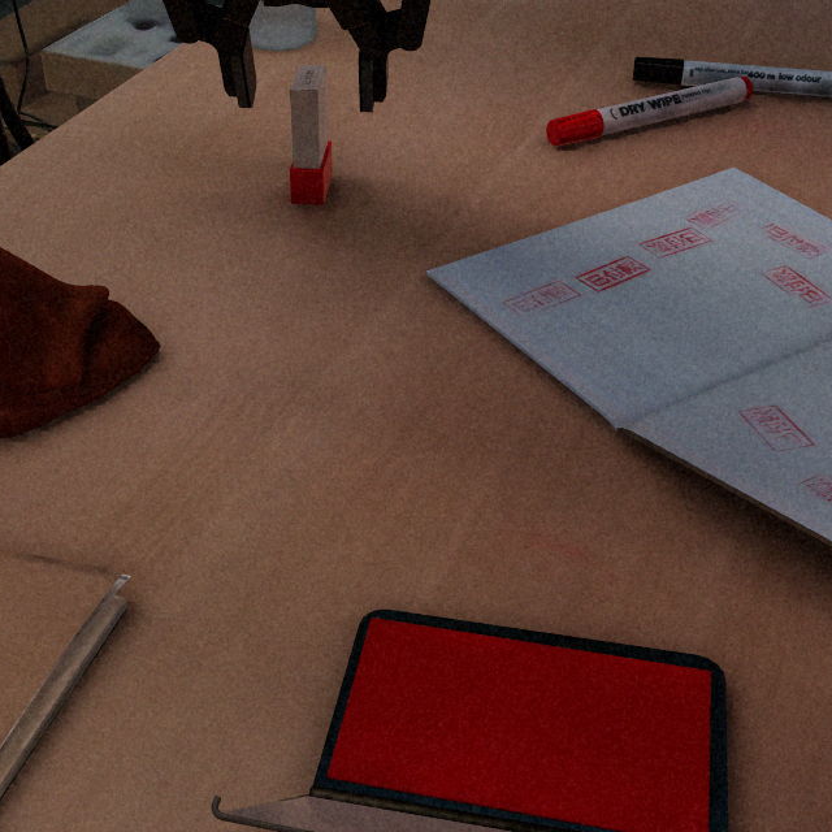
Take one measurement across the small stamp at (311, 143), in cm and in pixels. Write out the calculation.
Actual span ≈ 7.4 cm
Opposite edges: (311, 65), (311, 205)
Span in pixels = 205 − 65 = 140 px
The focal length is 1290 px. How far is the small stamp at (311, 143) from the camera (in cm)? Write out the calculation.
Distance = focal length × actual span ÷ span in pixels = 1290 × 7.4 ÷ 140 = 68.2 cm
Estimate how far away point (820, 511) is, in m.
0.475
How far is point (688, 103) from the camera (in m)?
0.794
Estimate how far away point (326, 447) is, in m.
0.543
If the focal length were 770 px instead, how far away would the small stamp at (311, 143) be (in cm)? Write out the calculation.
Distance = focal length × actual span ÷ span in pixels = 770 × 7.4 ÷ 140 = 40.7 cm
